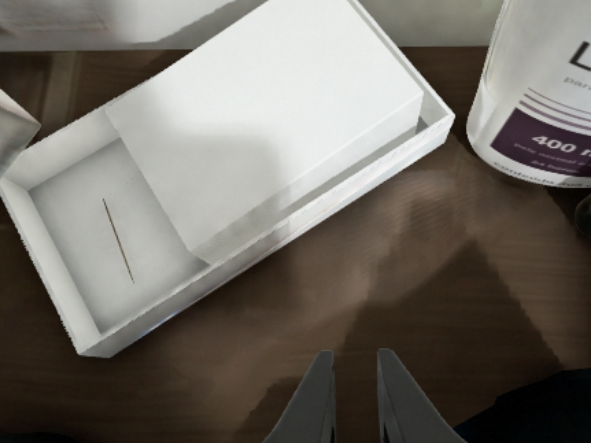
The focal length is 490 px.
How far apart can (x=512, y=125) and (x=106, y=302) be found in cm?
17.4

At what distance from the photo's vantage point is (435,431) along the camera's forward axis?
69 mm

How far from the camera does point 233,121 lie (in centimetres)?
19.0

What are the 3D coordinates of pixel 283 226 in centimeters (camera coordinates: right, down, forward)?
(-0.5, 0.2, 18.8)

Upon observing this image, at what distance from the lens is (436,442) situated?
6.6 cm

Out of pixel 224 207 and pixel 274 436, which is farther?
pixel 224 207

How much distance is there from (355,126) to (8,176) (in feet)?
0.48

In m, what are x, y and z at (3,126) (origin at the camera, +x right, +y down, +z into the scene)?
(-0.039, -0.013, 0.068)

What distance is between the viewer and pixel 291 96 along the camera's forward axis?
0.618ft

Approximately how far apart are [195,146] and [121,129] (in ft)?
0.11

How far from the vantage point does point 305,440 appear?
0.227 ft

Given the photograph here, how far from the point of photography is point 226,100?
7.61 inches

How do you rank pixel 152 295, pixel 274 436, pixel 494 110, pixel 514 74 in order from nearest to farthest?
pixel 274 436, pixel 514 74, pixel 494 110, pixel 152 295

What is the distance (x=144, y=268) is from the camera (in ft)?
0.69

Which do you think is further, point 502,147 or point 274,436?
point 502,147

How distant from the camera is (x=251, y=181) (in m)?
0.18

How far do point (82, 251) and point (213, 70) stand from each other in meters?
0.10
